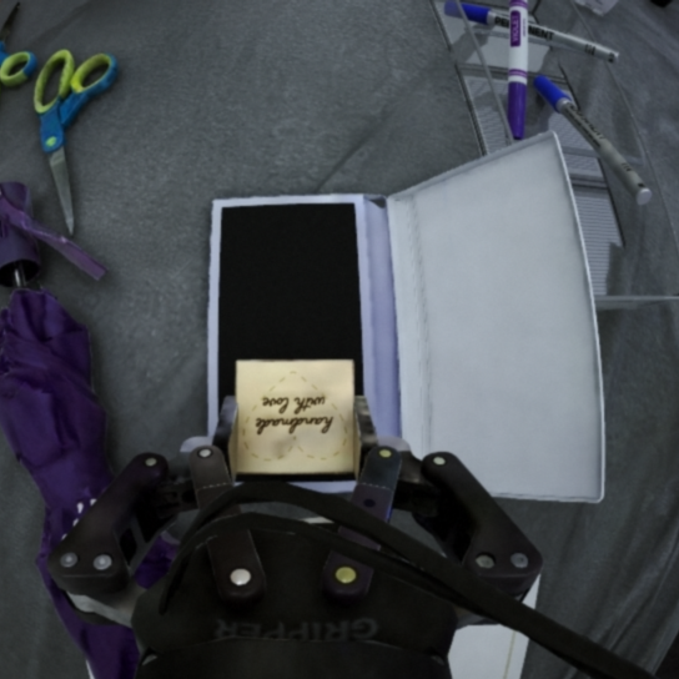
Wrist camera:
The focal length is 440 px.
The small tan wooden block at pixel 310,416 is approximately 0.048 meters in width.
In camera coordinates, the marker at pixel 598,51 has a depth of 0.235 meters.
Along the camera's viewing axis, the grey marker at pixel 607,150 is 0.222 meters out.
